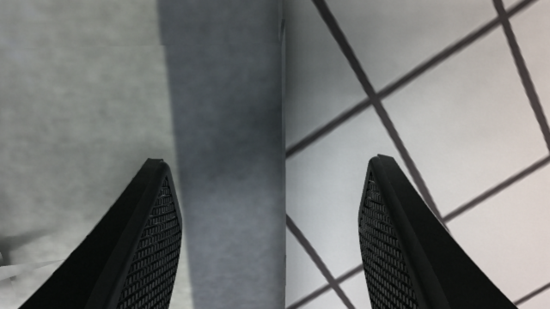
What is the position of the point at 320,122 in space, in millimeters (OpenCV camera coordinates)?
(13, -9, 123)

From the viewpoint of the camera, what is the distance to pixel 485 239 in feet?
0.475

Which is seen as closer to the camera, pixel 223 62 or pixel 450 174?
pixel 223 62

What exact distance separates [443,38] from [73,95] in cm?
9.4

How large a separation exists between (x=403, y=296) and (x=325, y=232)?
6.7 centimetres

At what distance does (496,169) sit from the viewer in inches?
5.31

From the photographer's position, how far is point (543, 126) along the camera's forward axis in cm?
13.1

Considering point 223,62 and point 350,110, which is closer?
point 223,62

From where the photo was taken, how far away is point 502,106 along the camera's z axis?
12.7 cm

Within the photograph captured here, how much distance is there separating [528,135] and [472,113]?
0.020m

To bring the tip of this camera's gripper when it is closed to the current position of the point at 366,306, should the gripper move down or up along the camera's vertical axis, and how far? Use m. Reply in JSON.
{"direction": "down", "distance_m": 0.045}

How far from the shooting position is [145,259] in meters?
0.075

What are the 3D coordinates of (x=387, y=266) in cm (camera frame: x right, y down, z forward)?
(2.0, 2.0, 7.8)

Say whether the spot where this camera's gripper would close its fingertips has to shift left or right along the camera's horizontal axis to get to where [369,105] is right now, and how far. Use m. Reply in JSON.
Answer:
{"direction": "right", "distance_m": 0.027}

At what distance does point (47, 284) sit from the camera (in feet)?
0.201

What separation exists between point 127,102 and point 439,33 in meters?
0.082

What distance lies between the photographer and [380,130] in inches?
4.95

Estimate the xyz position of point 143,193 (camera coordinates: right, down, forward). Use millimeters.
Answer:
(-24, 7, 79)

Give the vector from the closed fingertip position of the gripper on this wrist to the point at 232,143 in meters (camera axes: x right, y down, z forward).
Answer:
(-0.010, -0.010, 0.012)

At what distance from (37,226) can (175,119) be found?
0.045 meters

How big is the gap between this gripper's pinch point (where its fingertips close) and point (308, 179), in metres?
0.035

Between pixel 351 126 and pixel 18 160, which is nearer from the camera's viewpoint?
pixel 18 160

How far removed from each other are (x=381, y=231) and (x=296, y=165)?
4.8cm

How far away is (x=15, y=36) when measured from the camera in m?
0.093

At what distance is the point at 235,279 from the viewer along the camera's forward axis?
0.125 metres
